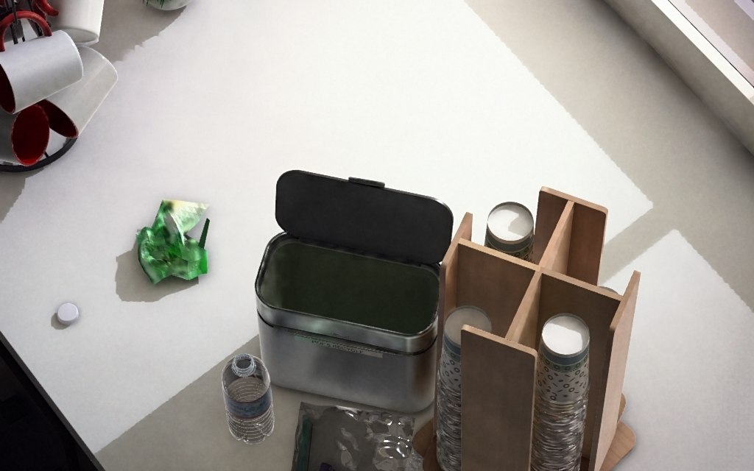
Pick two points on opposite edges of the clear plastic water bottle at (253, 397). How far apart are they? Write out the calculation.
True span ≈ 6.2 cm
Edges: (224, 401), (271, 395)
Span in pixels = sqrt((271 - 224)^2 + (401 - 395)^2) = 47 px
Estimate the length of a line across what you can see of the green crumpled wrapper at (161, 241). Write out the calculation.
True span ≈ 9.8 cm
Edges: (137, 240), (204, 243)
Span in pixels = sqrt((204 - 137)^2 + (243 - 240)^2) = 67 px
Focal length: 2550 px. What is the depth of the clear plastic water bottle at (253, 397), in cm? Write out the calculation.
Distance = focal length * true span / span in pixels = 2550 * 6.2 / 47 = 336.4 cm
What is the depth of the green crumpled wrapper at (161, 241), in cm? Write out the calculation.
Distance = focal length * true span / span in pixels = 2550 * 9.8 / 67 = 373.0 cm
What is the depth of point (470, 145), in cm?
371.5
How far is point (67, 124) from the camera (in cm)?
363.0
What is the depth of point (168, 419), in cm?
348.6
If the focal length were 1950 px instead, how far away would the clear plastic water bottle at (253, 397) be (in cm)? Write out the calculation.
Distance = focal length * true span / span in pixels = 1950 * 6.2 / 47 = 257.2 cm
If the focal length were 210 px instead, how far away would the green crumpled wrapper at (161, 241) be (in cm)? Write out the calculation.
Distance = focal length * true span / span in pixels = 210 * 9.8 / 67 = 30.7 cm
